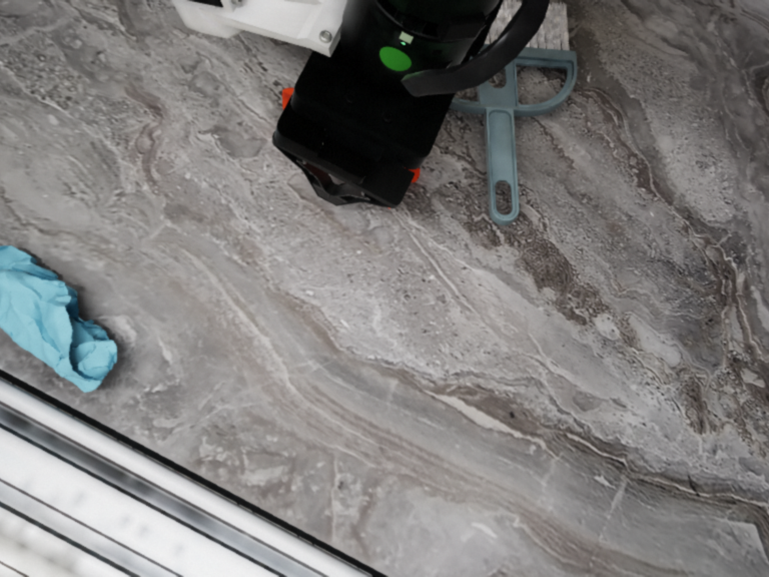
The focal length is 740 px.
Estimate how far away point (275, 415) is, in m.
0.383
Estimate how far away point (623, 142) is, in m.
0.471
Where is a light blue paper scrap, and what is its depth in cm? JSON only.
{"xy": [40, 323], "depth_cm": 36.0}
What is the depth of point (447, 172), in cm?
44.4
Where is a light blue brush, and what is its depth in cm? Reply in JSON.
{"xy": [500, 163], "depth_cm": 44.5}
